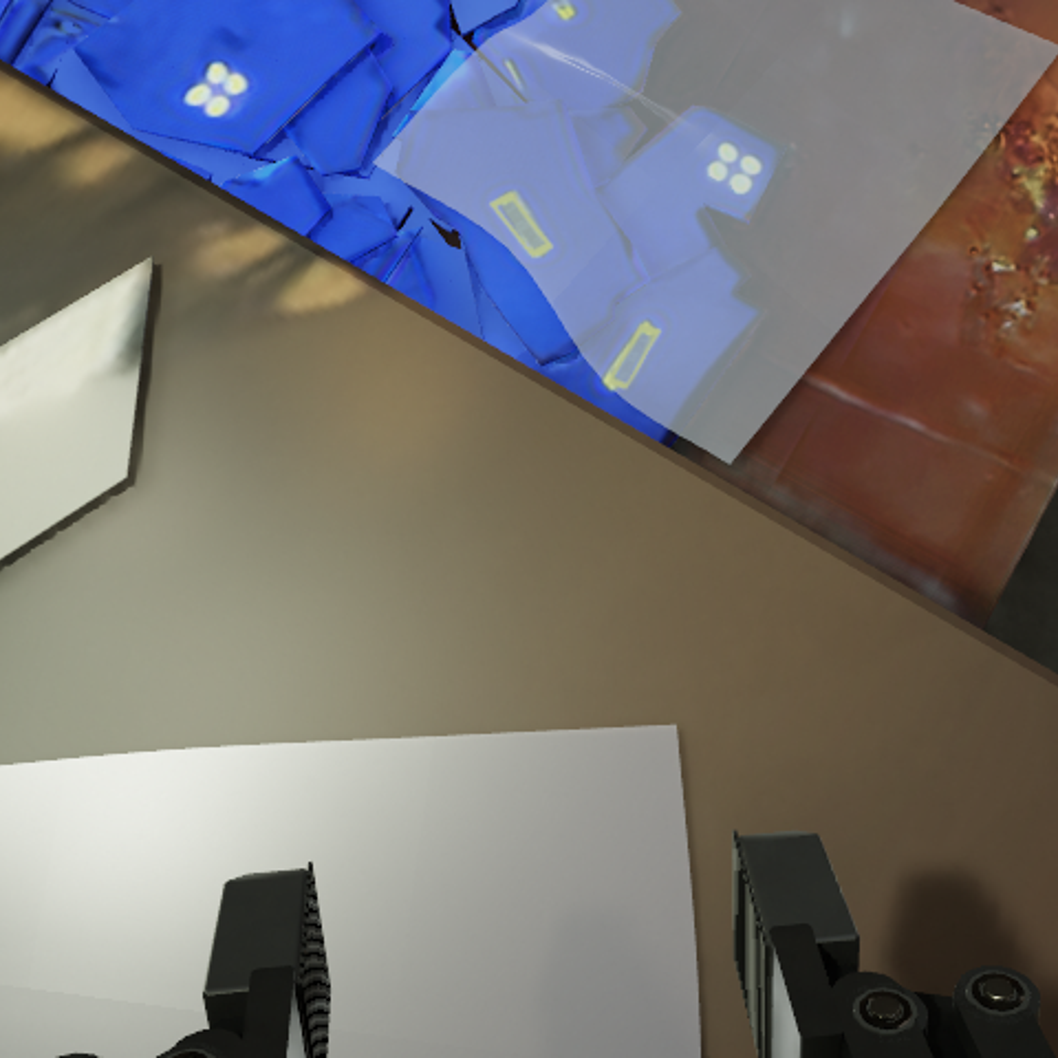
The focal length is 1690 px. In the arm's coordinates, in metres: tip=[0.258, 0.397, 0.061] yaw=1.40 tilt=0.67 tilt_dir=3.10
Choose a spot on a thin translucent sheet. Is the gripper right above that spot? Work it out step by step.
Thin translucent sheet: pixel (739, 126)
Going straight down, the gripper lands at: (561, 885)
Offset right in the picture ≈ 0.052 m
Offset up in the picture ≈ 0.189 m
Picture right, in the arm's axes = (cos(yaw), sin(yaw)) = (cos(1.40), sin(1.40)) = (0.170, 0.985)
Picture up, in the arm's axes = (-sin(yaw), cos(yaw)) = (-0.985, 0.170)
Move = offset right * picture right + offset up * picture up = 0.052 * (0.170, 0.985) + 0.189 * (-0.985, 0.170) = (-0.177, 0.083) m
Goal = tip + move = (0.258, 0.397) + (-0.177, 0.083) = (0.081, 0.480) m
Distance to move = sqrt((-0.177)^2 + 0.083^2) = 0.195 m
Lined up (within 0.02 m)? 0.195 >= 0.02, so no
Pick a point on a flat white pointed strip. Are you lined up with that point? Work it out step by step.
Flat white pointed strip: pixel (76, 397)
Going straight down, the gripper lands at: (561, 885)
Offset right in the picture ≈ -0.067 m
Offset up in the picture ≈ 0.077 m
Picture right, in the arm's axes = (cos(yaw), sin(yaw)) = (cos(1.40), sin(1.40)) = (0.170, 0.985)
Picture up, in the arm's axes = (-sin(yaw), cos(yaw)) = (-0.985, 0.170)
Move = offset right * picture right + offset up * picture up = -0.067 * (0.170, 0.985) + 0.077 * (-0.985, 0.170) = (-0.087, -0.053) m
Goal = tip + move = (0.258, 0.397) + (-0.087, -0.053) = (0.171, 0.344) m
Distance to move = sqrt((-0.087)^2 + (-0.053)^2) = 0.102 m
Lined up (within 0.02 m)? 0.102 >= 0.02, so no
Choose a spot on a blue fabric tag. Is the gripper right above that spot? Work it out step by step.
Blue fabric tag: pixel (331, 115)
Going straight down, the gripper lands at: (561, 885)
Offset right in the picture ≈ -0.056 m
Offset up in the picture ≈ 0.201 m
Picture right, in the arm's axes = (cos(yaw), sin(yaw)) = (cos(1.40), sin(1.40)) = (0.170, 0.985)
Picture up, in the arm's axes = (-sin(yaw), cos(yaw)) = (-0.985, 0.170)
Move = offset right * picture right + offset up * picture up = -0.056 * (0.170, 0.985) + 0.201 * (-0.985, 0.170) = (-0.208, -0.021) m
Goal = tip + move = (0.258, 0.397) + (-0.208, -0.021) = (0.050, 0.376) m
Distance to move = sqrt((-0.208)^2 + (-0.021)^2) = 0.209 m
Lined up (within 0.02 m)? 0.209 >= 0.02, so no
